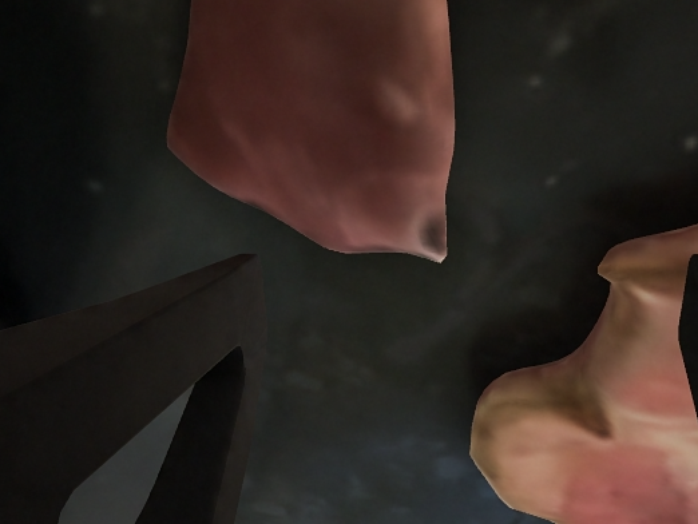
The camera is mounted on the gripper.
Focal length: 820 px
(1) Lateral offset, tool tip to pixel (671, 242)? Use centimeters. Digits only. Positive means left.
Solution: -3.7
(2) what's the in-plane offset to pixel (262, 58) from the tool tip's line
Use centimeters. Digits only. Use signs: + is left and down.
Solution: [2.9, -3.2]
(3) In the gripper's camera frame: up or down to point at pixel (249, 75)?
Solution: up
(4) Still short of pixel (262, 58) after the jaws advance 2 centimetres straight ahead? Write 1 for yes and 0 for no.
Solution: 0
